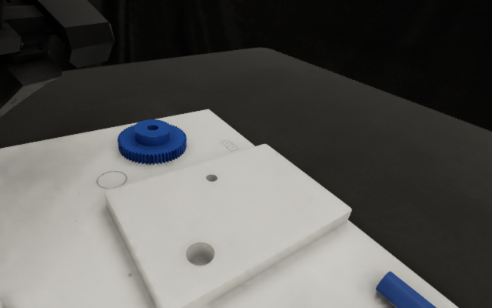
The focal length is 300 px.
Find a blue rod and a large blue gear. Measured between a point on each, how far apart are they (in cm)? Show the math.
Blue rod: at (391, 283), depth ≈ 17.9 cm
Large blue gear: at (134, 143), depth ≈ 27.7 cm
Offset across the image ≈ 20.6 cm
Depth offset = 27.7 − 17.9 = 9.8 cm
Total distance = √(offset across the image² + depth offset²) = √(20.6² + 9.8²) = 22.8 cm
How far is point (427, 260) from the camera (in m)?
0.22
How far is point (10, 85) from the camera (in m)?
0.19
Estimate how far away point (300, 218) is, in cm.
21.7
